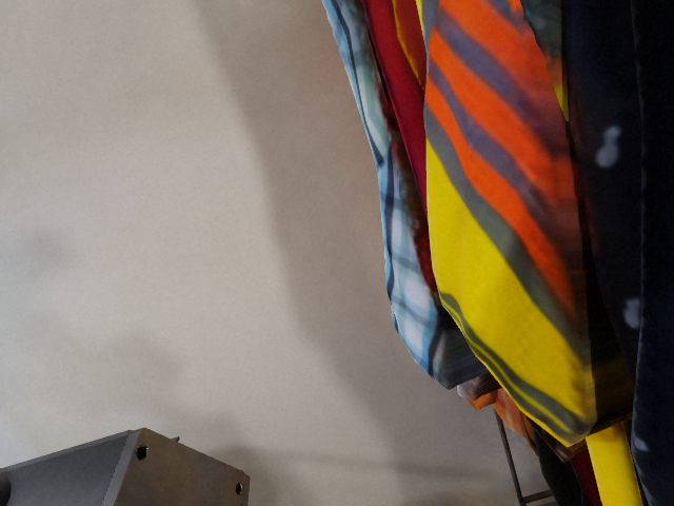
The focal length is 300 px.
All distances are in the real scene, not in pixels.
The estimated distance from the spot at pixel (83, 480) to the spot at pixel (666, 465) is 0.24 metres.
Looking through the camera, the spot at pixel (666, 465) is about 0.13 metres away.
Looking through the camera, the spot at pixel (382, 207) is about 0.27 metres away.
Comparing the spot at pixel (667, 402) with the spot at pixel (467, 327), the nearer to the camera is the spot at pixel (667, 402).
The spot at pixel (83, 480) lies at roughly 0.12 metres from the camera.
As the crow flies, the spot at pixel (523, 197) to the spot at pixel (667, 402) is 0.10 metres.
